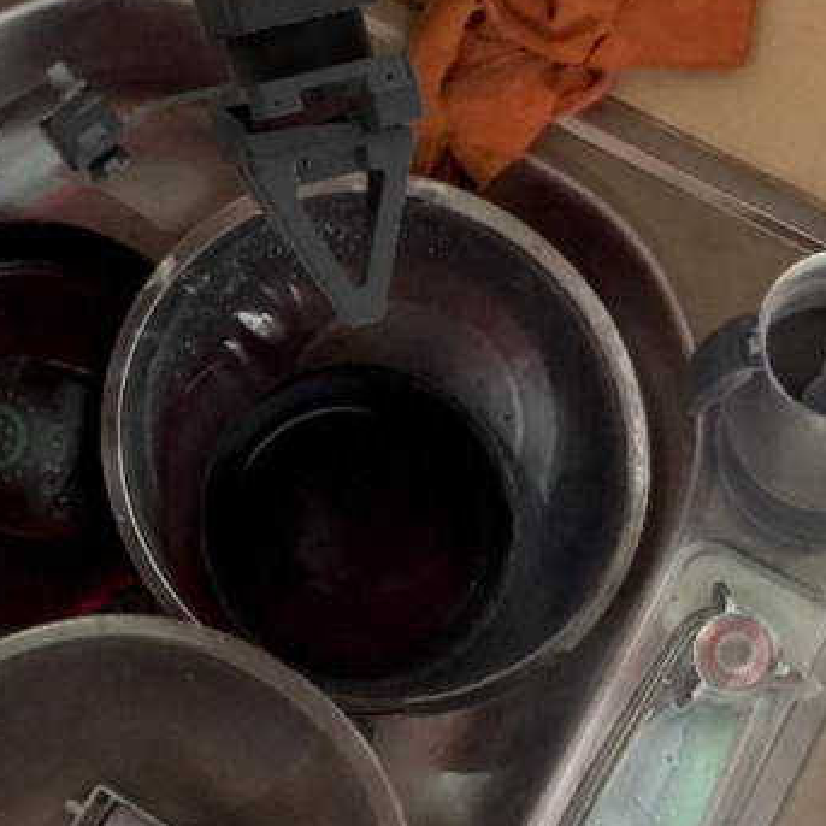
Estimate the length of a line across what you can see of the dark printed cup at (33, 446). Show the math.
Real span ≈ 8.6 cm
Opposite edges: (21, 536), (46, 361)
Apparent span = sqrt((46 - 21)^2 + (536 - 361)^2) = 177 px
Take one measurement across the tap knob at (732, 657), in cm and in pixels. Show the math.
Real span ≈ 5.0 cm
Opposite edges: (680, 707), (765, 627)
Apparent span = sqrt((765 - 680)^2 + (707 - 627)^2) = 117 px
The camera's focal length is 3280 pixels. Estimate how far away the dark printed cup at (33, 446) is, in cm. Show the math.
Depth = focal length * real span / apparent span = 3280 * 8.6 / 177 = 159.4 cm
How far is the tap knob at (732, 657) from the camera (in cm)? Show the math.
Depth = focal length * real span / apparent span = 3280 * 5.0 / 117 = 140.2 cm
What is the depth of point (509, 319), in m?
1.526
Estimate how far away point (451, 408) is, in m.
1.516
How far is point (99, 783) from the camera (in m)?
1.582
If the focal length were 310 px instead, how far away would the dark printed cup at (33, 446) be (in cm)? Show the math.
Depth = focal length * real span / apparent span = 310 * 8.6 / 177 = 15.1 cm
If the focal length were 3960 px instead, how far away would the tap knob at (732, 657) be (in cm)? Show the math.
Depth = focal length * real span / apparent span = 3960 * 5.0 / 117 = 169.2 cm
